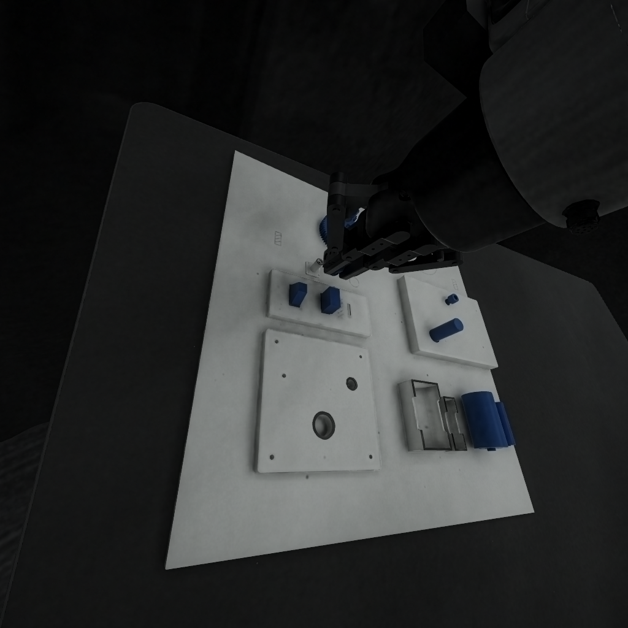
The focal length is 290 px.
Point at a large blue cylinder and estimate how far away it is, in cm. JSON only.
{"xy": [478, 407], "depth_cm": 32.7}
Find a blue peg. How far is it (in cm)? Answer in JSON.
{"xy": [454, 324], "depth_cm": 32.8}
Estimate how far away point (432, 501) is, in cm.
27.3
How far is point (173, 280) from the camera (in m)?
0.25
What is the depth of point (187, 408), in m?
0.21
